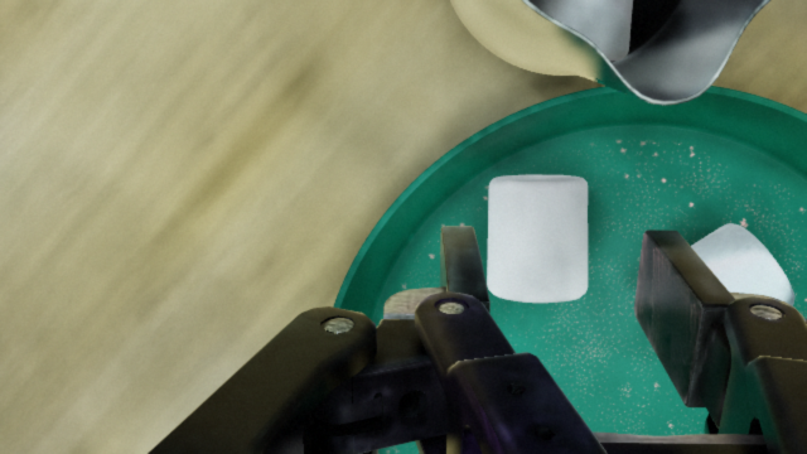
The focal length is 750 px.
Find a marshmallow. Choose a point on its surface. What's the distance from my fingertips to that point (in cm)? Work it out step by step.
Where the fingertips would meet: at (554, 264), depth ≈ 17.0 cm
Marshmallow: at (550, 251), depth ≈ 19.5 cm
Ahead = object depth - fingertip depth = 19.5 - 17.0 = 2.5 cm
Right of the fingertips ≈ 0.4 cm
Down from the fingertips ≈ -0.2 cm
Straight-line distance = sqrt(ahead^2 + right^2 + down^2) = sqrt(2.5^2 + 0.4^2 + (-0.2)^2) = 2.5 cm
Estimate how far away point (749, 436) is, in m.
0.10
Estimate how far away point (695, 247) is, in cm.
20.7
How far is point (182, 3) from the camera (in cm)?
21.9
